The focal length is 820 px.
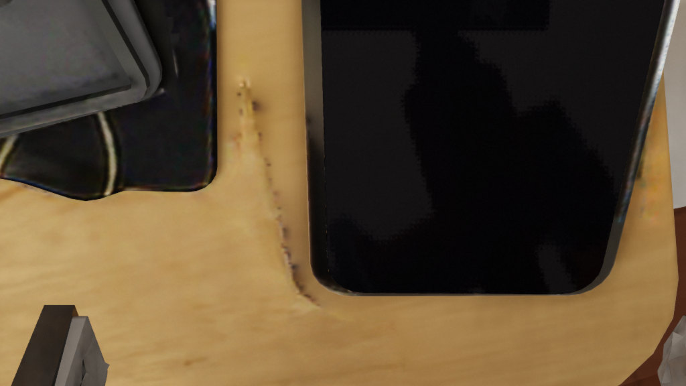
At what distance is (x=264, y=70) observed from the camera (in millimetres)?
192

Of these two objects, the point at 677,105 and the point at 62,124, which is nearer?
the point at 62,124

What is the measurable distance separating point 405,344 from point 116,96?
0.109 meters

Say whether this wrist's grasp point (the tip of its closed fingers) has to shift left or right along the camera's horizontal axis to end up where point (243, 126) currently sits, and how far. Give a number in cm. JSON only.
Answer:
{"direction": "left", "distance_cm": 3.0}

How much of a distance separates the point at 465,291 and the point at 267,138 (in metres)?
0.065

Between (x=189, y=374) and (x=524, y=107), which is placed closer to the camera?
(x=524, y=107)

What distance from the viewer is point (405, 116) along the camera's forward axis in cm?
18.7

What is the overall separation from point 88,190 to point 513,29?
111 mm

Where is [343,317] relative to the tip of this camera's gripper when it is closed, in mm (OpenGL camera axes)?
(-6, -13, -110)

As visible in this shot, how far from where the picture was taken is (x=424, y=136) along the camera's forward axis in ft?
0.621

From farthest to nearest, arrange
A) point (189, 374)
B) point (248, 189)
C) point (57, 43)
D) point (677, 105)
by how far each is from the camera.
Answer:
point (677, 105) → point (189, 374) → point (248, 189) → point (57, 43)

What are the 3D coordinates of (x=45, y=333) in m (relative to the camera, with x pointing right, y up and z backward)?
(-0.042, -0.020, -0.115)

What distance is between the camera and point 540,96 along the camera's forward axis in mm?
184

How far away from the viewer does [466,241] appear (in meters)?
0.205

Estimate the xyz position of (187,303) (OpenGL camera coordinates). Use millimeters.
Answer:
(-43, -31, -230)

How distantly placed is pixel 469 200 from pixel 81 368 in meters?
0.110

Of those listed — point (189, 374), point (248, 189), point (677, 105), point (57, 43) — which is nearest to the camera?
point (57, 43)

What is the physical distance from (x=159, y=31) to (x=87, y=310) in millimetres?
89

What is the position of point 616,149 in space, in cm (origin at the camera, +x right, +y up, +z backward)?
(6.4, 1.0, -19.1)

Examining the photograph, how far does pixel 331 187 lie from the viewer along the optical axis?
0.645 feet

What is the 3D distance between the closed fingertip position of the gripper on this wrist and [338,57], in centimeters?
7.6

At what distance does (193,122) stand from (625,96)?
3.93 inches

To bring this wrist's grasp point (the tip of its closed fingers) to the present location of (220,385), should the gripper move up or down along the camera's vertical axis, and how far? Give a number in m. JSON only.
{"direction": "down", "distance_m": 0.035}

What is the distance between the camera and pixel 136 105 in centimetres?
19.4

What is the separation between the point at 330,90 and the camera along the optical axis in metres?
0.183

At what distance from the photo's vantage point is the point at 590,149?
19.1 cm
